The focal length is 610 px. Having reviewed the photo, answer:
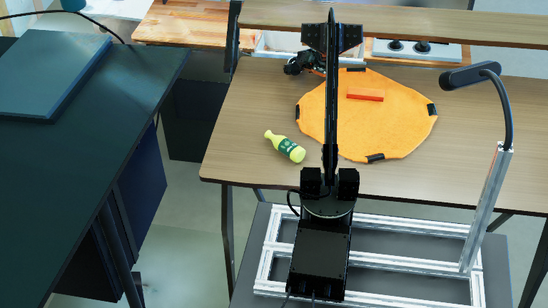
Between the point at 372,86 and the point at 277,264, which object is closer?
the point at 277,264

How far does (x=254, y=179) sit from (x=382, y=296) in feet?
1.246

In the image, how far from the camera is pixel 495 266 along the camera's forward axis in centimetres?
108.3

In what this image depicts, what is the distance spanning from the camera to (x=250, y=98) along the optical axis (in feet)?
4.754

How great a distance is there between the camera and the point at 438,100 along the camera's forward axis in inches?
56.20

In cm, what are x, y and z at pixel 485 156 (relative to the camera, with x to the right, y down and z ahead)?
(44.7, 0.5, 129.6)

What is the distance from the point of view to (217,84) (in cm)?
201.8

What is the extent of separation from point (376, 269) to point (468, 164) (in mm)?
354

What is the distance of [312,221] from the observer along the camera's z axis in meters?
1.041

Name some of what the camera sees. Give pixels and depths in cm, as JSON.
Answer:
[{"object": "red block", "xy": [369, 92], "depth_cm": 142.9}, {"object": "laptop", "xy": [60, 60], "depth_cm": 166.9}]

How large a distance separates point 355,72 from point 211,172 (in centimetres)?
46.5

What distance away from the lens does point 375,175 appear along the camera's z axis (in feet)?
4.146

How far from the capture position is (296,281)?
980mm

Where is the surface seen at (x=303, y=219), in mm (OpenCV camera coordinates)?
(51, 113, 1053)

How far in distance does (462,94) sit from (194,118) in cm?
100.9

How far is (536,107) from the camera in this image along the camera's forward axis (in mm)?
1403

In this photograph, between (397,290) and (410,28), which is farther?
(410,28)

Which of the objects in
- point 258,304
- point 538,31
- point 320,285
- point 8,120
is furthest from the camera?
point 8,120
